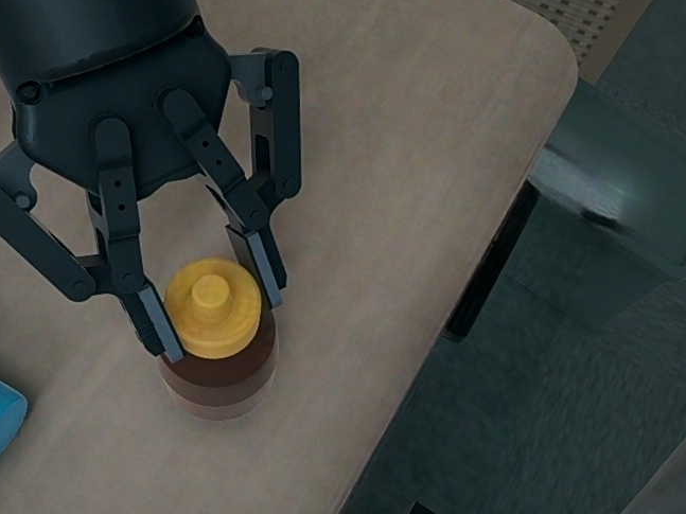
Query: Quick check: how far is the spot at <180, 249> from the spot at <439, 78>? Report lengths in cm.
Result: 21.9
Query: Quick check: how far is the spot at <139, 172> from the spot at <305, 476>? Report lengths in cm.
Result: 20.5
Query: Quick check: how far is the spot at <292, 270> from the spot at <37, 240>? Report lengths in cm.
Result: 20.8
Query: Determine whether the spot at <139, 172> is located at a distance greater than 70 cm from the camera.
Result: no
Query: Estimate the distance between the camera and the spot at <292, 270>. Report lengths in cm.
Result: 47.4
Query: How far is the spot at <439, 78> beyond the spot at <305, 476> as seen from the camera? Report lengths in cm.
Result: 13.0
Query: Which is farther from the spot the photo was taken from, the spot at <646, 278> or the spot at <180, 249>?
Result: spot at <646, 278>
Query: depth of the spot at <37, 240>
Report lengths in cm.
Result: 28.2
